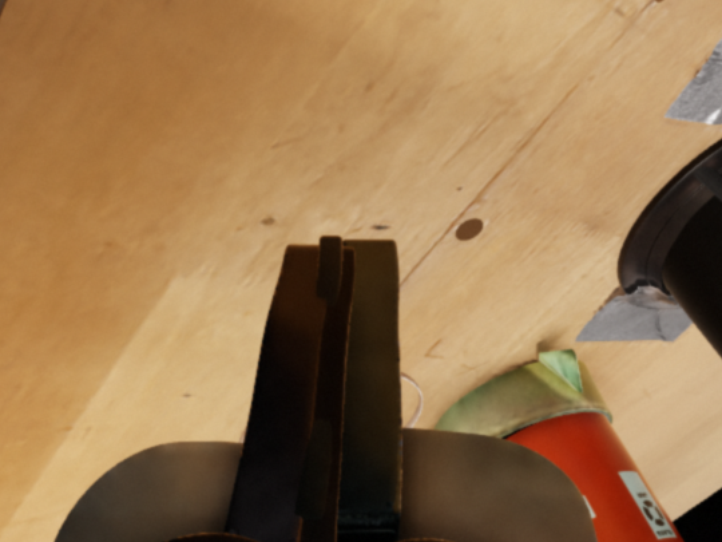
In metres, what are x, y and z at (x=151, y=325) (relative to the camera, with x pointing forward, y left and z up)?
(0.232, 0.063, -0.016)

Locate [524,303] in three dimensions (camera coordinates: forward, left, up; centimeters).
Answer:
(29.6, -6.3, -1.2)

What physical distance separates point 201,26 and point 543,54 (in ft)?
0.30

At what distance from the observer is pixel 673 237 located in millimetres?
280

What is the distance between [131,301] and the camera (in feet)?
0.72

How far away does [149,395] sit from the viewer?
0.846ft

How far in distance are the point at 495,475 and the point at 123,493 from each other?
0.03 m

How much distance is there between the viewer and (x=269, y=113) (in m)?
0.19

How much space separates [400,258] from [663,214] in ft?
0.34

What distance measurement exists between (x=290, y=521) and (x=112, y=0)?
0.439 feet

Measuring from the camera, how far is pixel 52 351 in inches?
8.87

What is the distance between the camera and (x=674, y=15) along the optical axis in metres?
0.21

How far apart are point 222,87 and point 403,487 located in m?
0.14

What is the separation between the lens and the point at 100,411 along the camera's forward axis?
25.5 centimetres

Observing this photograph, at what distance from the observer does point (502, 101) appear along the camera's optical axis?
0.21 meters

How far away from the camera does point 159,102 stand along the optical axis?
174 mm

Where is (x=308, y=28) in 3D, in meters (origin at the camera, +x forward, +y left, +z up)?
(0.173, 0.012, 0.056)
